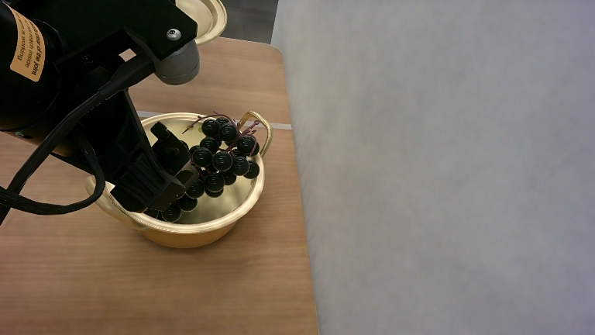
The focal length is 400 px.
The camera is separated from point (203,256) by 44.0 centimeters.
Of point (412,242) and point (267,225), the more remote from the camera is point (267,225).
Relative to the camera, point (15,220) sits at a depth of 41.6 centimeters.
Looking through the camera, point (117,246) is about 42.4 centimeters away.
